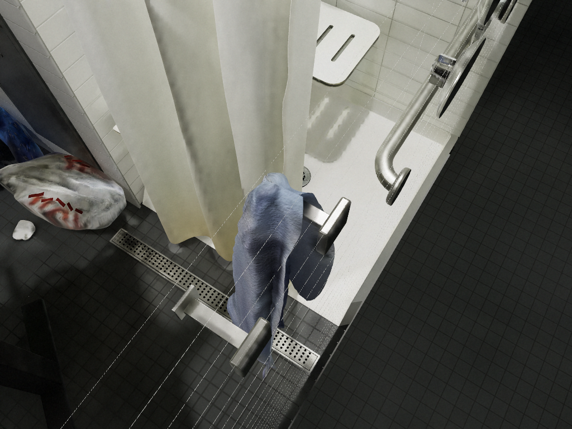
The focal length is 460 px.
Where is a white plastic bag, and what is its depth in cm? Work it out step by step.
Location: (87, 202)
Opposite edges: (17, 163), (114, 220)
Apparent size = √((114 - 17)² + (220 - 163)²) = 113 px
Physical size ≈ 42.4 cm
Depth = focal length × physical size / apparent size = 460 × 42.4 / 113 = 172.6 cm
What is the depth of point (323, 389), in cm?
157.8
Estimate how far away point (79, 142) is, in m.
1.616
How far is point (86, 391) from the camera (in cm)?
158.1
